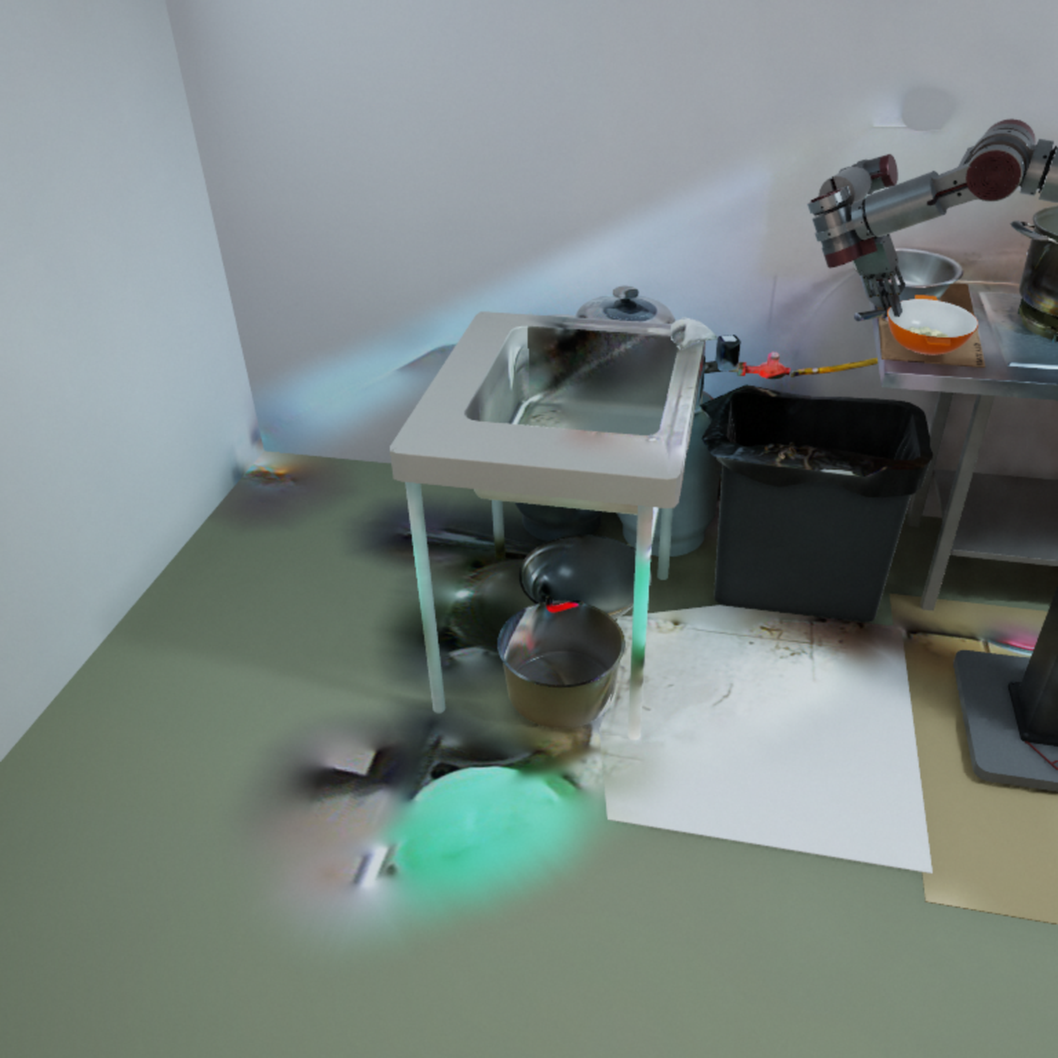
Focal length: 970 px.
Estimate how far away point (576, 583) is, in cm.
288.5
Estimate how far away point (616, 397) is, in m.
2.571
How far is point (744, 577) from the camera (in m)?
2.715
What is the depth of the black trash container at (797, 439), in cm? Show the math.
Physical span ≈ 56.1 cm
Edge pixels: (705, 430), (932, 453)
Apparent span = √((932 − 705)² + (453 − 430)²) = 228 px
Depth = focal length × physical span ÷ apparent span = 970 × 56.1 ÷ 228 = 238.7 cm
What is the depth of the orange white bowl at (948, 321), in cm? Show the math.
Physical span ≈ 19.5 cm
Edge pixels: (889, 308), (965, 341)
Apparent span = √((965 − 889)² + (341 − 308)²) = 83 px
Depth = focal length × physical span ÷ apparent span = 970 × 19.5 ÷ 83 = 227.9 cm
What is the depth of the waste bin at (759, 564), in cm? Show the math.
Physical span ≈ 46.1 cm
Edge pixels: (717, 533), (891, 562)
Apparent span = √((891 − 717)² + (562 − 533)²) = 176 px
Depth = focal length × physical span ÷ apparent span = 970 × 46.1 ÷ 176 = 254.1 cm
